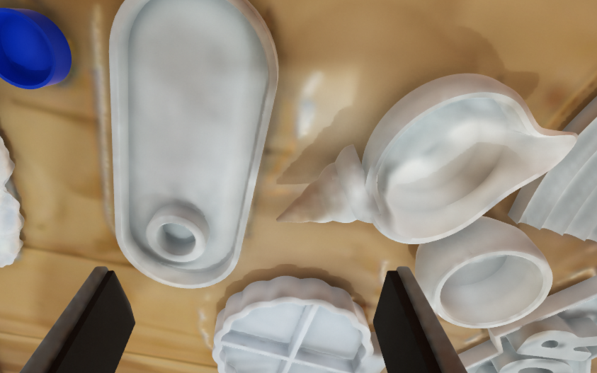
direct distance the white oval candle tray at (220,93)–the white scalloped dish at (333,338)	170 mm
range delta the white scalloped dish at (333,338) minus the white oval candle tray at (220,93)	71 mm
distance camera to the blue bottle cap at (12,39)	124 mm
foreground pick, the white conch dish at (413,162) vs point (534,134)	point (534,134)
